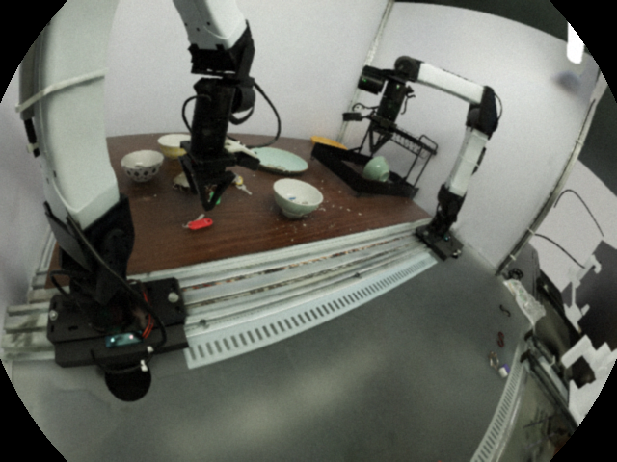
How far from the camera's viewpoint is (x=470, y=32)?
1.673 ft

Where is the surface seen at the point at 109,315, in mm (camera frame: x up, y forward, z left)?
(-87, 163, 206)

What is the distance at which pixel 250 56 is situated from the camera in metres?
0.244

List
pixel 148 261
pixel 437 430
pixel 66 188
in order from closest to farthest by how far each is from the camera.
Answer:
pixel 66 188 < pixel 437 430 < pixel 148 261

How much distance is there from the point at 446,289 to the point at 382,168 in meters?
0.502

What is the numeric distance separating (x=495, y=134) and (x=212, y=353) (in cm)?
99.7

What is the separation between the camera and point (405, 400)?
23.5cm

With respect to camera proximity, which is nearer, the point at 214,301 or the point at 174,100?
the point at 214,301

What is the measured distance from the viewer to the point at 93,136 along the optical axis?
0.335ft

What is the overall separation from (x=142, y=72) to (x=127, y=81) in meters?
0.062

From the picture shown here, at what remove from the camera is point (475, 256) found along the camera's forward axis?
26.26 inches

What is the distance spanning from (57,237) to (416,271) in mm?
609

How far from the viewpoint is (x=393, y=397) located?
0.237 m

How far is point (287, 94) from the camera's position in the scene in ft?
2.981

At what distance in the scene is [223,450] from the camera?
0.467ft

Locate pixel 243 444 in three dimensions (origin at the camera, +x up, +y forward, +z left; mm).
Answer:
(-217, 155, 66)

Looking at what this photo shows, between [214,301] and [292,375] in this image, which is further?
[214,301]
